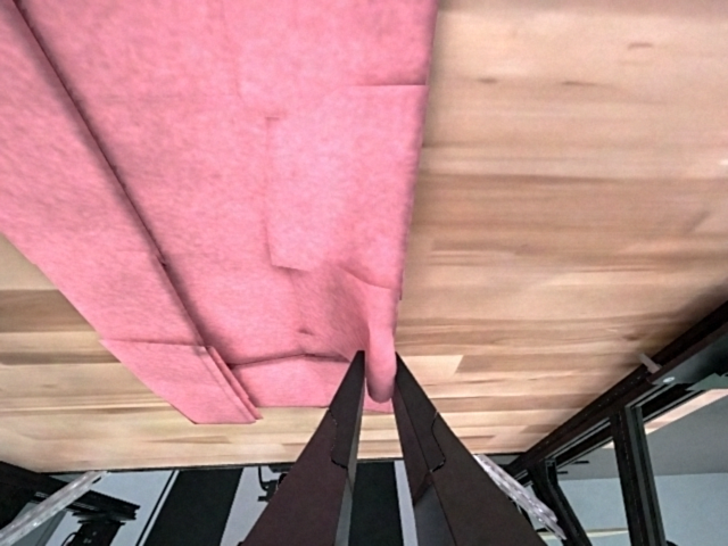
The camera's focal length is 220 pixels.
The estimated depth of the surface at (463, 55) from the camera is 0.090 meters.
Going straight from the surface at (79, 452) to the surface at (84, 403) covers 0.186 meters.
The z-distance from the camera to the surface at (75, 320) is 0.169 meters.
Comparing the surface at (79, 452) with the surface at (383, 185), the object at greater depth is the surface at (79, 452).
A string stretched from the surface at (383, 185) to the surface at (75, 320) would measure 0.252 meters.
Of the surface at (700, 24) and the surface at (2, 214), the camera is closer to the surface at (700, 24).
